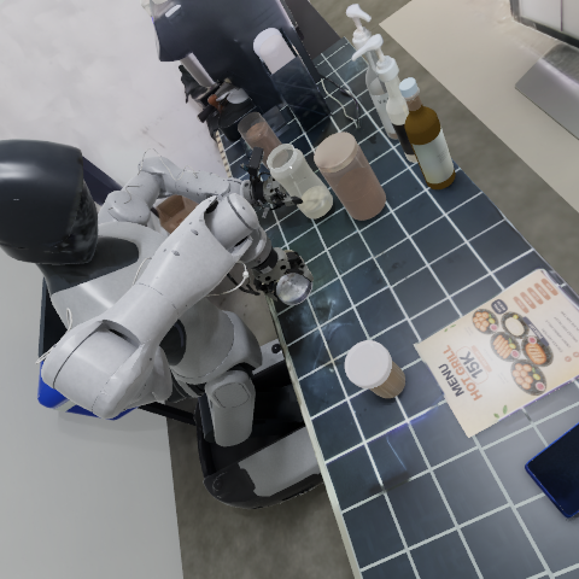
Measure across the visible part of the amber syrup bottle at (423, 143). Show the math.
True size ≈ 7.2 cm
Opposite edges: (412, 148), (444, 137)
Size in pixels = √((444 − 412)² + (148 − 137)²) = 34 px
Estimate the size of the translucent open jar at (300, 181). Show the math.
True size ≈ 21.5 cm
Opposite edges: (274, 149), (326, 213)
Size in pixels = √((326 − 274)² + (213 − 149)²) = 82 px
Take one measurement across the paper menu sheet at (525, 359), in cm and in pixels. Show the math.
True size ≈ 21.1 cm
Opposite edges: (489, 299), (547, 395)
Size in pixels = √((547 − 489)² + (395 − 299)²) = 112 px
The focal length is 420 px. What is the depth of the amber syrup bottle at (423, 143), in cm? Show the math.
Distance from the camera = focal length × true size ÷ size in pixels = 420 × 7.2 ÷ 34 = 88.9 cm
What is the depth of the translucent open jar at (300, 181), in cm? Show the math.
Distance from the camera = focal length × true size ÷ size in pixels = 420 × 21.5 ÷ 82 = 110.1 cm
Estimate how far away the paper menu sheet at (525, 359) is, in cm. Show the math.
Distance from the camera = focal length × true size ÷ size in pixels = 420 × 21.1 ÷ 112 = 79.1 cm
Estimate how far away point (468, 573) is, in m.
0.688
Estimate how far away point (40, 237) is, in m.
0.730
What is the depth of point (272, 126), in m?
1.459
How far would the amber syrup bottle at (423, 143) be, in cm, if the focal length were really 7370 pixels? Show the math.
Distance from the camera = focal length × true size ÷ size in pixels = 7370 × 7.2 ÷ 34 = 1560.7 cm
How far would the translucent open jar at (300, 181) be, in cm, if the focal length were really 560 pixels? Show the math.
Distance from the camera = focal length × true size ÷ size in pixels = 560 × 21.5 ÷ 82 = 146.8 cm
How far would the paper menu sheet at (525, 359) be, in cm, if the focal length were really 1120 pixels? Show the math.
Distance from the camera = focal length × true size ÷ size in pixels = 1120 × 21.1 ÷ 112 = 211.0 cm
